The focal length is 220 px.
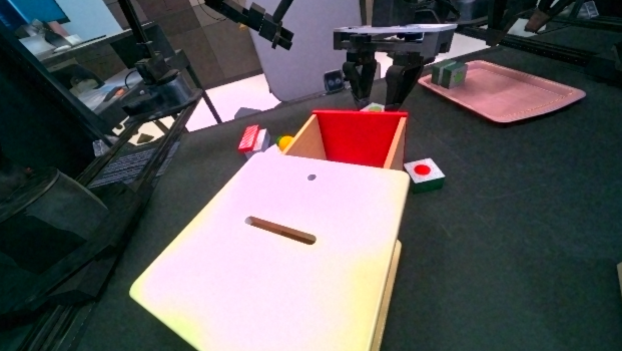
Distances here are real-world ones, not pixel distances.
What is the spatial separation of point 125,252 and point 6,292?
0.348 ft

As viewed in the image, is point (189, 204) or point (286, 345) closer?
point (286, 345)

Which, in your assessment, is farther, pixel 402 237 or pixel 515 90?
pixel 515 90

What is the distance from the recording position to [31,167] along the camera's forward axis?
17.72 inches

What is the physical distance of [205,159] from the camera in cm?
45.8

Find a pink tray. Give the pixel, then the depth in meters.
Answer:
(506, 94), 0.387 meters

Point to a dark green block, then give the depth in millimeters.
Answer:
[438, 70], 443 millimeters

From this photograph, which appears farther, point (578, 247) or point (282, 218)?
point (578, 247)

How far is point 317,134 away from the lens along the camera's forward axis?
0.299 m

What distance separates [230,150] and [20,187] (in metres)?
0.274

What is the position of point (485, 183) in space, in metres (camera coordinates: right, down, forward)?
(0.214, 0.009, 0.270)

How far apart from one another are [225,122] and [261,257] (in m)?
0.506

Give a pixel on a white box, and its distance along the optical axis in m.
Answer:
(308, 282), 0.123 m

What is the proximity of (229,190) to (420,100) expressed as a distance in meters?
0.411

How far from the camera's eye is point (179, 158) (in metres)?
0.485

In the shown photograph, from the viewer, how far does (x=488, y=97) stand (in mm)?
392

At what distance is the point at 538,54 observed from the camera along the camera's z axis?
46.8 cm

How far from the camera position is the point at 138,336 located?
23.0 cm

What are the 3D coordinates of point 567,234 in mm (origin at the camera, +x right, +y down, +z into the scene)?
(245, 56, 210)

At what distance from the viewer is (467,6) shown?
2.069ft
